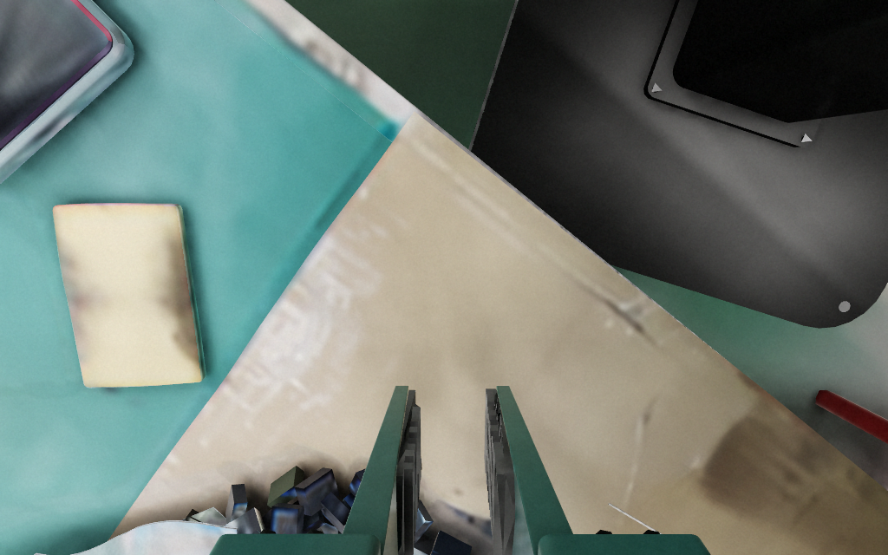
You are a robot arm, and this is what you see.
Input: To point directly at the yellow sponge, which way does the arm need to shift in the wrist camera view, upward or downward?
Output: Up
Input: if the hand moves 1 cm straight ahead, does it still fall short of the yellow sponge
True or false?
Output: True
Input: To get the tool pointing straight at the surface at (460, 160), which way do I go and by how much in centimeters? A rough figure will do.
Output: 0 cm to the right / 8 cm up
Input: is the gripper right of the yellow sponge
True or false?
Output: True
